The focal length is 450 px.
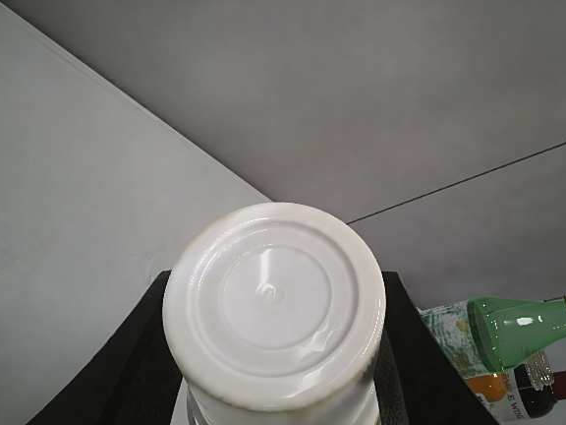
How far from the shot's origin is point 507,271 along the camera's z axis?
632 millimetres

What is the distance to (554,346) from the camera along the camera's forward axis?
687mm

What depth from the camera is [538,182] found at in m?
0.456

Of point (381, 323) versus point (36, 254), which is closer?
point (381, 323)

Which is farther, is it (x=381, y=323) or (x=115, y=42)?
(x=115, y=42)

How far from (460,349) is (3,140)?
1.133 ft

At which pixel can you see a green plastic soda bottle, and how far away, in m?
[481,348], 0.342 m

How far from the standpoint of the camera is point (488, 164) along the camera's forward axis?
0.432 metres

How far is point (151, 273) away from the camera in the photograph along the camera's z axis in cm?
31.8

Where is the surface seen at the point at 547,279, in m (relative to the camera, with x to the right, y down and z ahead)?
(0.400, 0.102, 0.659)

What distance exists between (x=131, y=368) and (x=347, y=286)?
1.83 inches

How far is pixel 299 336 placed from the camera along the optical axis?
0.092 metres

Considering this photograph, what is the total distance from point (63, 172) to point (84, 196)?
1.9cm

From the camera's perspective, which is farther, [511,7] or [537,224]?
[537,224]

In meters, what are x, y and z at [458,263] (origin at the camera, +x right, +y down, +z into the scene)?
(0.242, 0.070, 0.610)

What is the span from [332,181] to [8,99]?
0.919ft

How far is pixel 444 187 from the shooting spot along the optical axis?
46.6 centimetres

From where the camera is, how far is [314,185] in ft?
1.516
